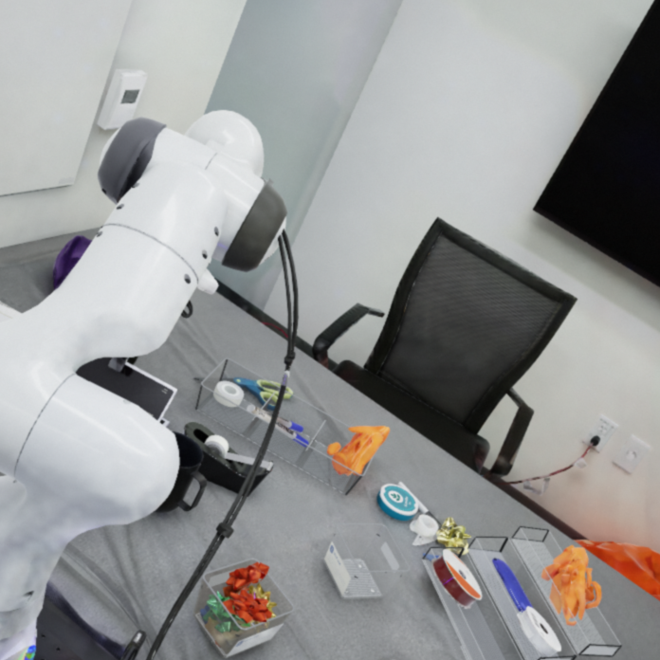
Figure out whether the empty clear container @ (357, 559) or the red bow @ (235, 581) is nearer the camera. The red bow.
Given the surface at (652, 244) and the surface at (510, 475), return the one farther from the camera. The surface at (510, 475).
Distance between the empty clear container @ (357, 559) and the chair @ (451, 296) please 1.20 metres.
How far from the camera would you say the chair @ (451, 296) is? 2.57 metres.
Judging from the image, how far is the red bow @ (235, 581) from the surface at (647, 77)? 1.96 metres.
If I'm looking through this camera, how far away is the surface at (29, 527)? 0.83 metres.
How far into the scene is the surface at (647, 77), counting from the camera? 2.55 metres.
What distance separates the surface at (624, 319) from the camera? 2.88 metres.
